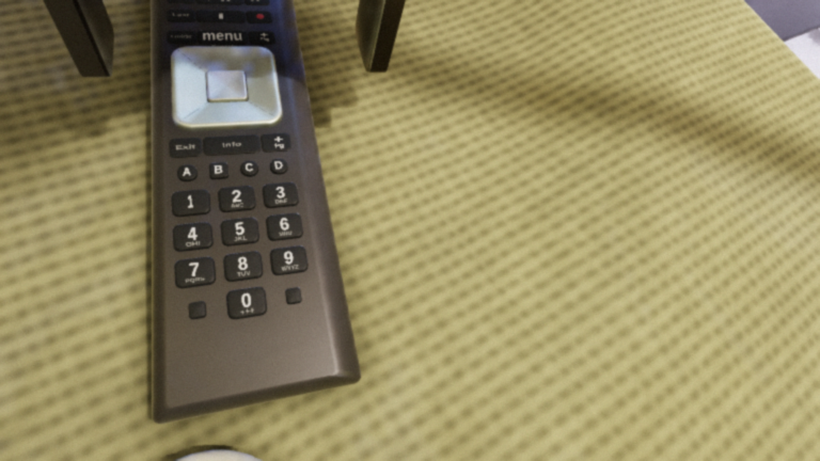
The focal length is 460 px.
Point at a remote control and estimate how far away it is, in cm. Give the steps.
Position in the image: (281, 287)
Endpoints: (151, 212), (329, 211)
Size in pixels = sqrt((329 - 151)**2 + (212 - 211)**2) = 178 px
Real size ~ 5.2 cm
Distance = focal length * real size / size in pixels = 460 * 5.2 / 178 = 13.4 cm
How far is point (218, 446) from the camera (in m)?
0.13
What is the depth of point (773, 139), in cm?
21.9
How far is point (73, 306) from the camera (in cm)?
13.8
